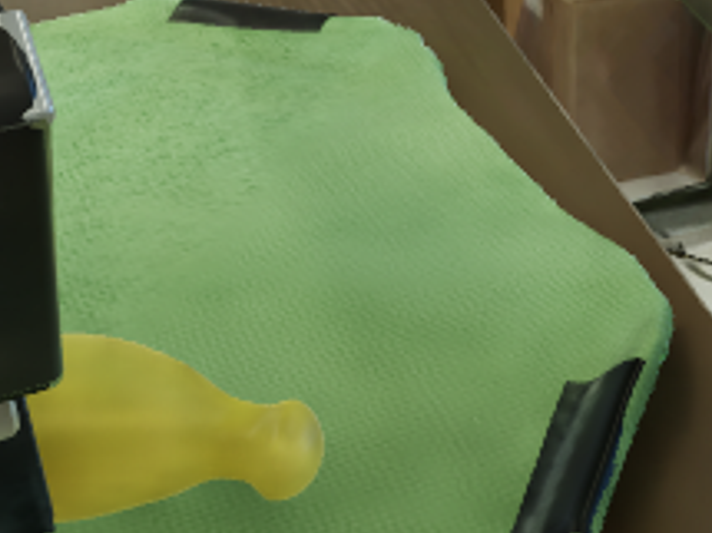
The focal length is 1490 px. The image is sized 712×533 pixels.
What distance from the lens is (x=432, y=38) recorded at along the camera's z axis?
44.4cm

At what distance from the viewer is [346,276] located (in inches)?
12.78

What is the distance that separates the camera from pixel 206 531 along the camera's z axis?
25.8 cm

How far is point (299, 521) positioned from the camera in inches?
10.15

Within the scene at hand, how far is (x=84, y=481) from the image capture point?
0.225 m

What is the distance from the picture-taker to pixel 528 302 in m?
0.310

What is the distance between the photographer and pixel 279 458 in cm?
22.8

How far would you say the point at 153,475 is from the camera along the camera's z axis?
0.749 feet

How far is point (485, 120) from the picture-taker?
39.5 cm
